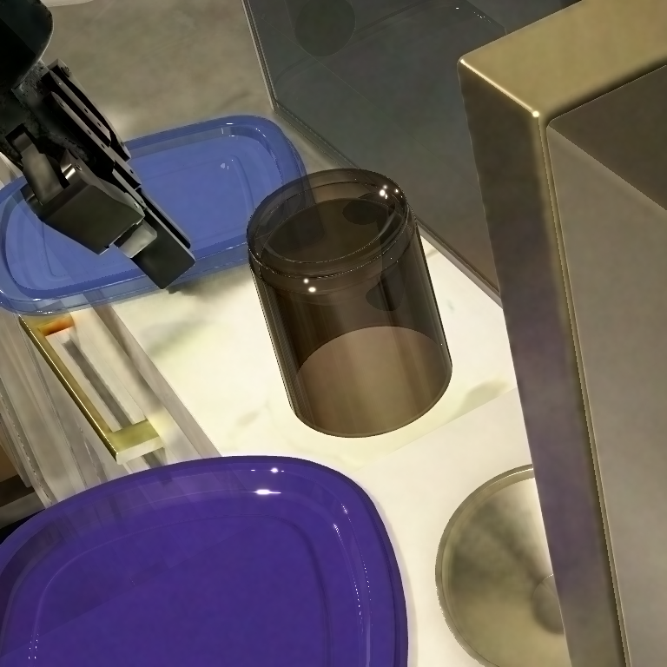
Judging by eye, the translucent mug at (x=348, y=235) is 813mm from the camera.
Of point (x=163, y=101) and point (x=567, y=13), the more remote from the camera is point (x=163, y=101).
The real-world distance between point (x=160, y=231) and point (x=155, y=358) is approximately 59mm.
